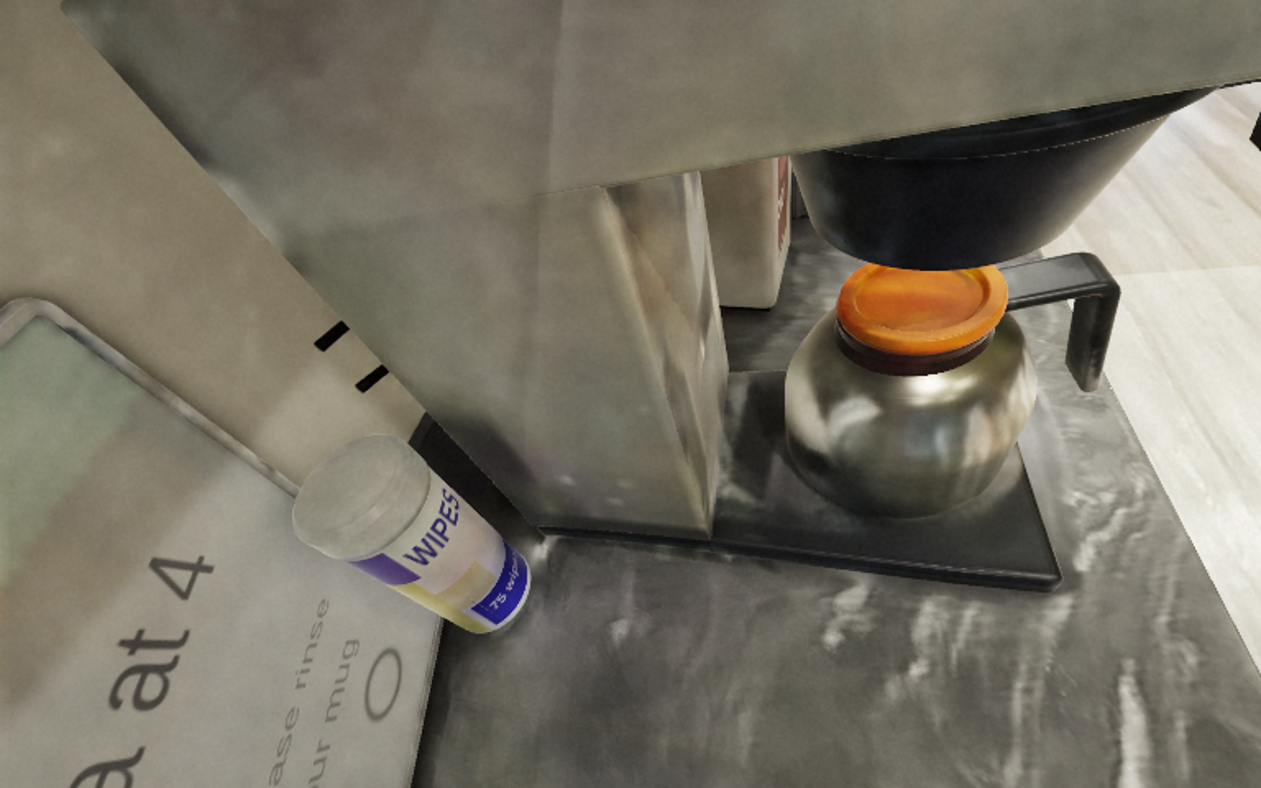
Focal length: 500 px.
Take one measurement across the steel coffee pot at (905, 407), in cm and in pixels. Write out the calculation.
Real size ≈ 23.0 cm
Edges: (784, 396), (1099, 379)
Size in the image = √((1099 − 784)² + (396 − 379)²) = 315 px
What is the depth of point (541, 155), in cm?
18.1
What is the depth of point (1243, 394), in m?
1.221
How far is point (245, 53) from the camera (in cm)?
17.2
